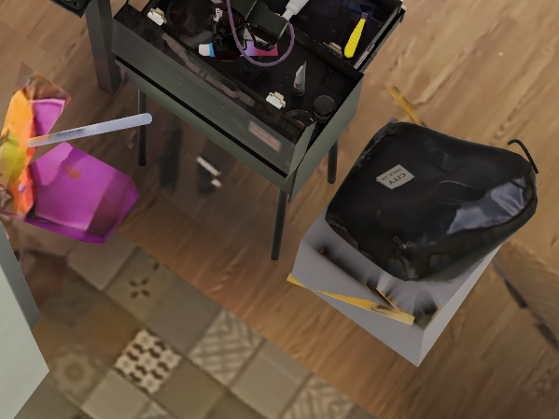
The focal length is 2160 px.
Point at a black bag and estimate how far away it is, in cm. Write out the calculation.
Location: (390, 214)
Edge pixels: (367, 142), (501, 243)
Size in pixels = √((501 − 367)² + (243 − 142)²) = 168 px
Real size ≈ 37.1 cm
Depth = focal length × real size / size in pixels = 2160 × 37.1 / 168 = 477.0 cm
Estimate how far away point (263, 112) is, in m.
4.19
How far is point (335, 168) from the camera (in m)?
5.14
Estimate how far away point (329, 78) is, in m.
4.47
